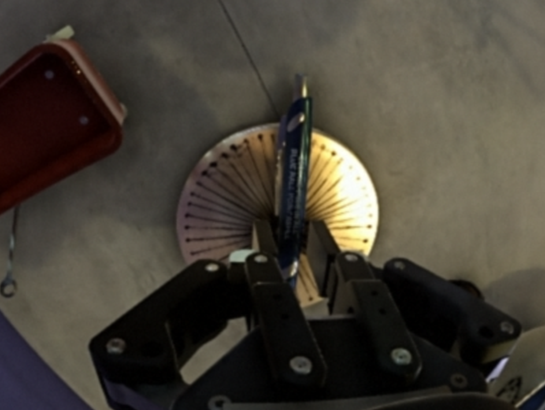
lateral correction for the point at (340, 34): right
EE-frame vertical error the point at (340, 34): 3.9 inches up
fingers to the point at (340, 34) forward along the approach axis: 0.4 inches
